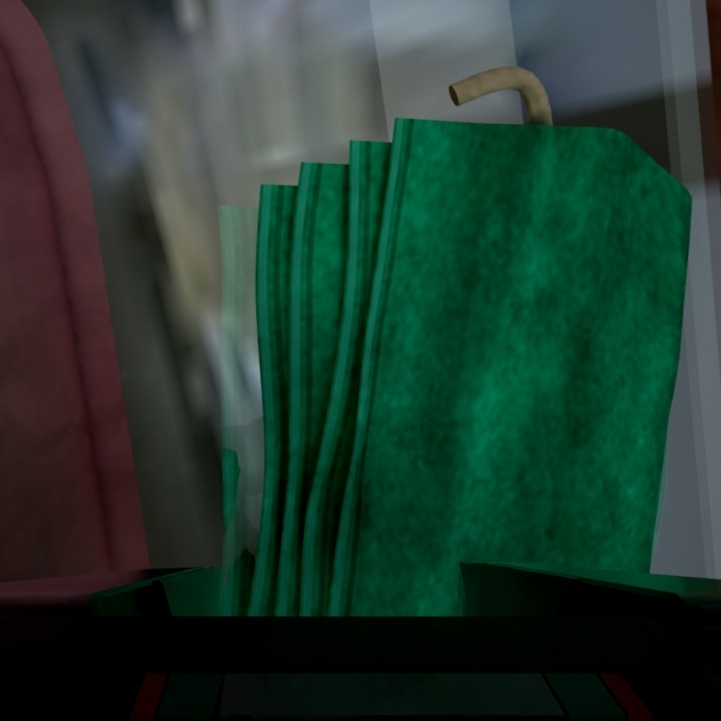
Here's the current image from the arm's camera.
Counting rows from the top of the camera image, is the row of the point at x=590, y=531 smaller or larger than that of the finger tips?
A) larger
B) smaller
B

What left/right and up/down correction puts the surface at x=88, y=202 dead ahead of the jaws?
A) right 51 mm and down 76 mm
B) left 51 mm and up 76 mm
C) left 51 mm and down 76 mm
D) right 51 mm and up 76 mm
B

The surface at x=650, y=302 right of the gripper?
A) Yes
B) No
A

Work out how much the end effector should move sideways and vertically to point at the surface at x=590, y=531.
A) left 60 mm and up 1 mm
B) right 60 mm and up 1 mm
B

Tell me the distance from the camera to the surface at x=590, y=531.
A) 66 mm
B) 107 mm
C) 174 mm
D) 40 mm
C

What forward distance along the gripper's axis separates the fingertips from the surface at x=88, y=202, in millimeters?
17 mm

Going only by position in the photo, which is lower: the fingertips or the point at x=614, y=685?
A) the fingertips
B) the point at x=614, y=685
B

